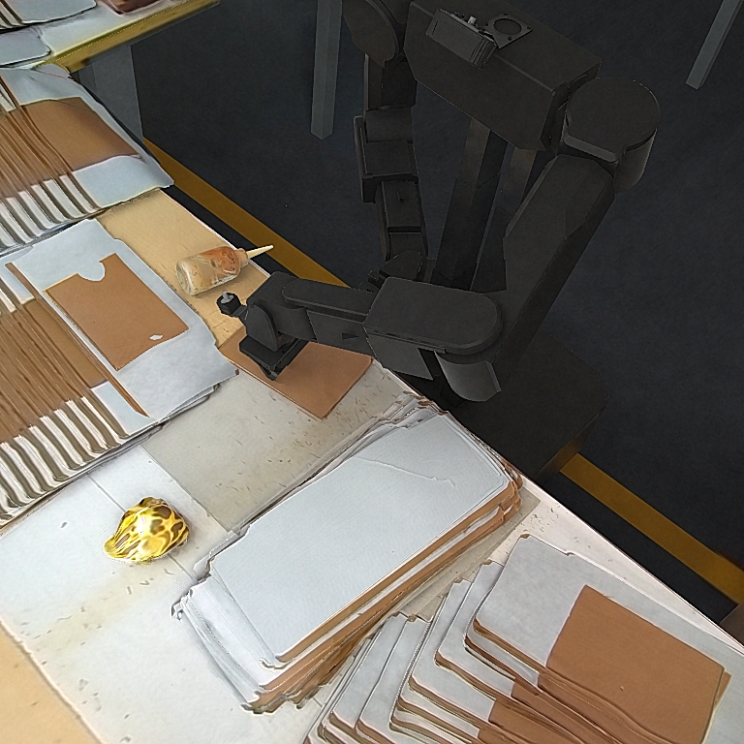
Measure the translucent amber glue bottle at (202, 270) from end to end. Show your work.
Actual size ≈ 11.0 cm
Opposite edges: (178, 279), (240, 258)
Size in pixels = √((240 − 178)² + (279 − 258)²) = 65 px
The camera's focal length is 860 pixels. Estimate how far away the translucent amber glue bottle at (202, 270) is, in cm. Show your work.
Depth = focal length × actual size ÷ size in pixels = 860 × 11.0 ÷ 65 = 145.5 cm
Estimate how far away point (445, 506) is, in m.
1.229
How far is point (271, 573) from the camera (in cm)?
114.9
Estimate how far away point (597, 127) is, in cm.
111.3
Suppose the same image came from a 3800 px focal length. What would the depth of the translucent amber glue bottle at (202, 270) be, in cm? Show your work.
Depth = focal length × actual size ÷ size in pixels = 3800 × 11.0 ÷ 65 = 643.1 cm
